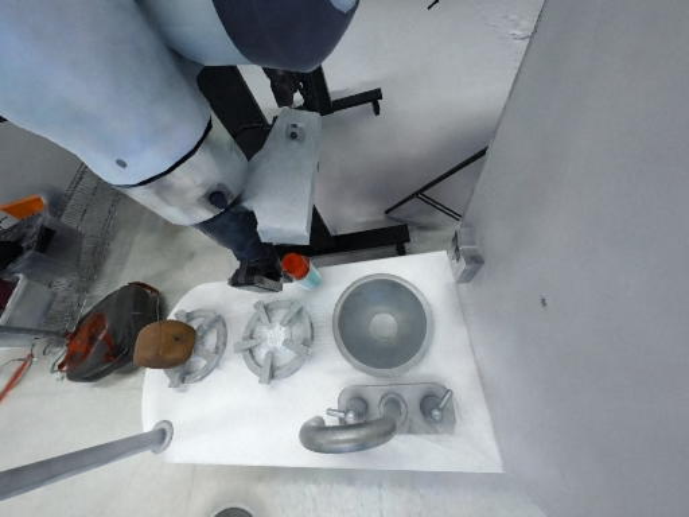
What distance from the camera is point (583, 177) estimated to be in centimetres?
11.5

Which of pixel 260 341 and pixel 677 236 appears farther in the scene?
pixel 260 341

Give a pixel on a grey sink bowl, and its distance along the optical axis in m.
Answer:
[403,330], 0.425 m

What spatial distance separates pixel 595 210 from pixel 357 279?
0.334 meters

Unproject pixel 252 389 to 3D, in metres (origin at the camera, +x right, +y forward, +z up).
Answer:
(-0.153, 0.389, -0.218)

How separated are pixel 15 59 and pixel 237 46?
0.290 ft

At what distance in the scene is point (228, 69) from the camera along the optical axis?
0.350 m

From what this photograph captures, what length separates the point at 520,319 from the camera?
0.644 ft

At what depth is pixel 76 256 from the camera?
3.553ft

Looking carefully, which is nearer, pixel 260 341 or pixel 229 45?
pixel 229 45

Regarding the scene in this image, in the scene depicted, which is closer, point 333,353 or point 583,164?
point 583,164

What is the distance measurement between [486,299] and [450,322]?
0.112 meters

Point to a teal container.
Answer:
(314, 276)

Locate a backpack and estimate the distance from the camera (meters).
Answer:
(117, 335), 0.852 meters

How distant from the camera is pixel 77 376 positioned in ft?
2.830

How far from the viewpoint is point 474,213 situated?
0.261 meters

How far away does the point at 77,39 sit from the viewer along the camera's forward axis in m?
0.098

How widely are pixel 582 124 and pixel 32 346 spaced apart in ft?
6.317

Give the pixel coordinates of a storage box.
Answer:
(57,253)

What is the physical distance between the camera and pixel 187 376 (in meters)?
0.413

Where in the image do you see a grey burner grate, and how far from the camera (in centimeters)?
(206, 342), 43.5 centimeters

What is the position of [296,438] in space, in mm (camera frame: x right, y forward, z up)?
(-71, 346, -265)
